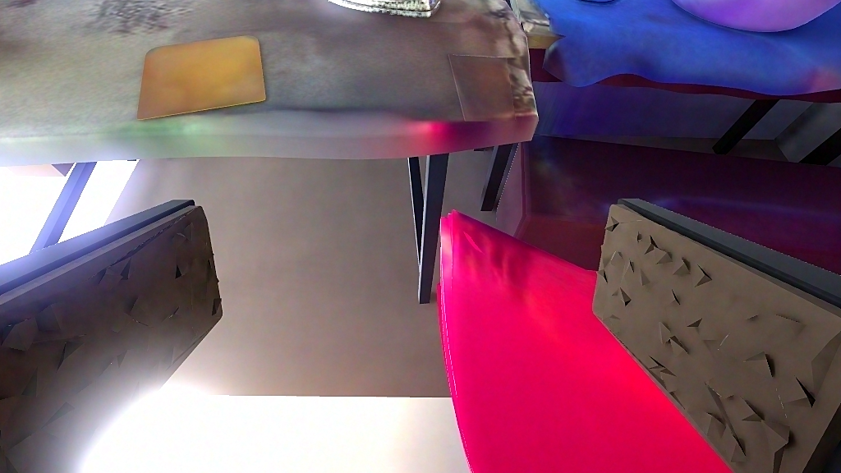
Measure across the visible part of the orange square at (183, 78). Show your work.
Real size ≈ 15.5 cm
Opposite edges: (141, 84), (261, 67)
Size in pixels = √((261 - 141)² + (84 - 67)²) = 121 px
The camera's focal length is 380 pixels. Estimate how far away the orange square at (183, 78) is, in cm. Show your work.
Distance from the camera = focal length × real size / size in pixels = 380 × 15.5 / 121 = 48.7 cm
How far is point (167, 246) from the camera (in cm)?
6.3
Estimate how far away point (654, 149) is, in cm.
101.5
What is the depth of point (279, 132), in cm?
47.0
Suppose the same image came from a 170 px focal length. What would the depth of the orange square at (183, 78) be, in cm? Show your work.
Distance from the camera = focal length × real size / size in pixels = 170 × 15.5 / 121 = 21.8 cm
